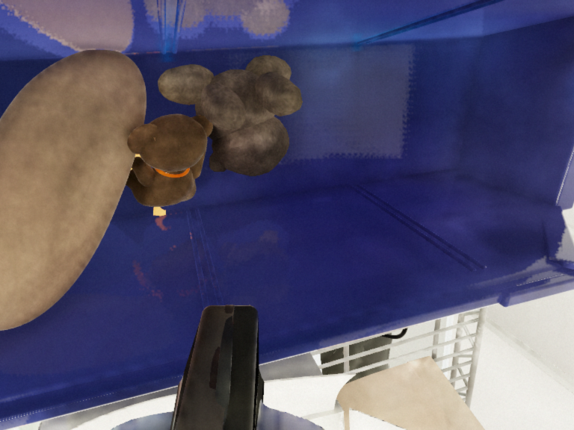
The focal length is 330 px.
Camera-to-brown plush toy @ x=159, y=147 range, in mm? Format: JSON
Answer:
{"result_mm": 149}
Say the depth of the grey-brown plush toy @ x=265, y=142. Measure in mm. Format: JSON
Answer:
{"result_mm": 182}
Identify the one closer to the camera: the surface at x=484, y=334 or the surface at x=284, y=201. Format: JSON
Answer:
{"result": "surface at x=284, y=201"}
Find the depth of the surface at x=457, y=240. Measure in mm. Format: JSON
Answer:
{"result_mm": 187}
